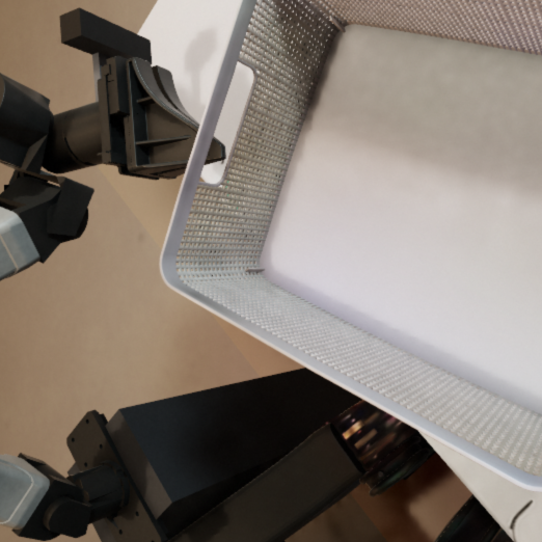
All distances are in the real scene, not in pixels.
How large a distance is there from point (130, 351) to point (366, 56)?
141.9cm

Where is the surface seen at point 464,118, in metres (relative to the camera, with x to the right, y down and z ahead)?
(0.158, -0.124, 0.467)

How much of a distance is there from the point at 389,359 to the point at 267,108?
0.240m

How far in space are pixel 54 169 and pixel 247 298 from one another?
242 millimetres

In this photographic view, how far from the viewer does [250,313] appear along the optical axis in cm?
47.4

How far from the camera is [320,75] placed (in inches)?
21.59

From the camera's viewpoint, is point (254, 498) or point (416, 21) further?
point (254, 498)

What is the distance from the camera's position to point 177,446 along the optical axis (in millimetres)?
806

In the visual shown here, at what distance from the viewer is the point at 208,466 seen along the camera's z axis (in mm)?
815

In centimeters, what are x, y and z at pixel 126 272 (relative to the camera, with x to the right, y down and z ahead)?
(-43.5, 0.3, 179.8)

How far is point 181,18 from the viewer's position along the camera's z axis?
658mm

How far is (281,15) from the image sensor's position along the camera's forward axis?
0.484 metres

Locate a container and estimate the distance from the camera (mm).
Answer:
(541, 133), 434 mm

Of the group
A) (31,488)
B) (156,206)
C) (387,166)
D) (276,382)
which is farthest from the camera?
(156,206)

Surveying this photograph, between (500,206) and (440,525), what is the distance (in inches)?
39.21

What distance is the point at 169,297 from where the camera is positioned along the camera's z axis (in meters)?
1.694

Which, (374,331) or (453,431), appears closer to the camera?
(453,431)

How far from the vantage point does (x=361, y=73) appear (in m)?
0.522
